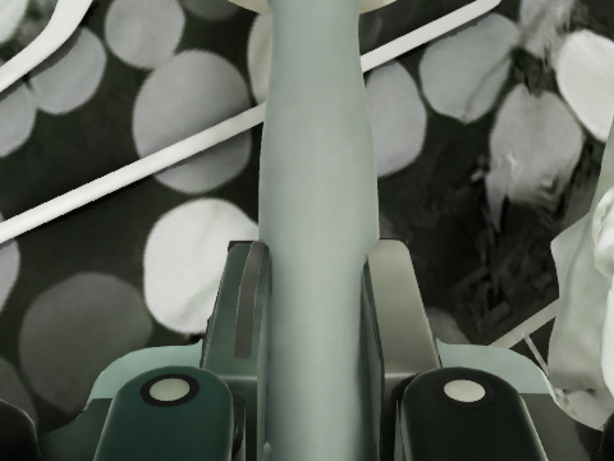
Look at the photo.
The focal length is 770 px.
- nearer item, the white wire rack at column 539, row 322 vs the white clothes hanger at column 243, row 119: The white wire rack.
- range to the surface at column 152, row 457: 6.6 cm.
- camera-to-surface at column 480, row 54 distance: 53.2 cm.
